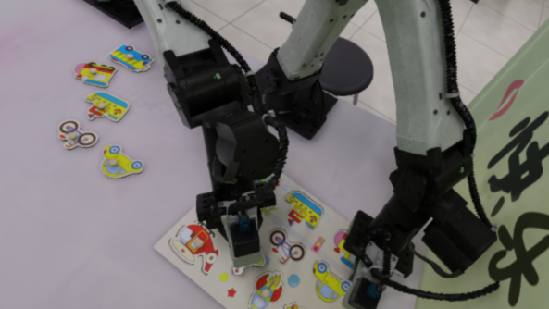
The distance from the camera to the point at (451,56) is 259 mm.
The distance from the camera to the point at (42,292) is 484 mm.
The distance from the camera to the point at (395,207) is 392 mm.
The distance from the camera to the point at (2,305) is 476 mm.
The distance from the camera to the point at (22,160) is 578 mm.
The distance from the camera to the point at (348,30) is 2016 mm.
The distance from the camera to the point at (278,281) is 496 mm.
The distance from the point at (278,281) to the point at (451,56) is 398 mm.
